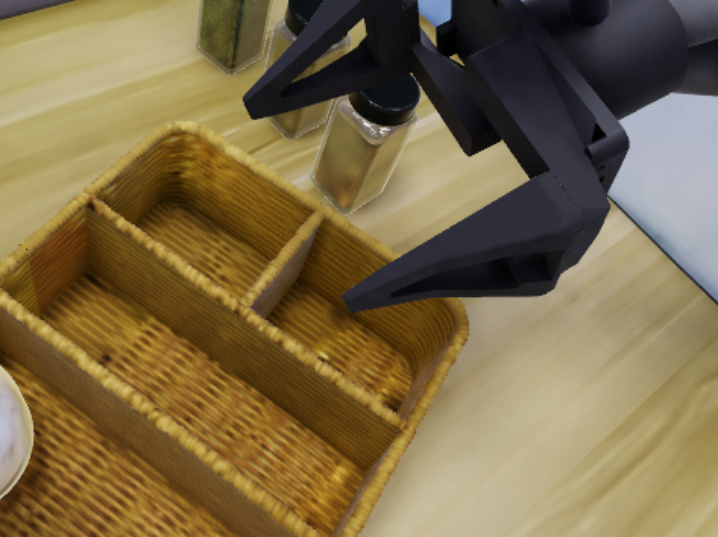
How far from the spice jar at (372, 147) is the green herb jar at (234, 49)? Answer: 15.6 centimetres
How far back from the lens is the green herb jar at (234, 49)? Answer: 51.7 centimetres
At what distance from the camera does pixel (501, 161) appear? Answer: 57.2 centimetres
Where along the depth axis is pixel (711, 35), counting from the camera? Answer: 25.4 centimetres
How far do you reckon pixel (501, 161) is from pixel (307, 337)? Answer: 23.3 centimetres
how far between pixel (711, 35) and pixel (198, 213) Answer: 31.6 centimetres
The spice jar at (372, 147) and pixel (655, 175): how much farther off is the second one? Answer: 11.1 centimetres
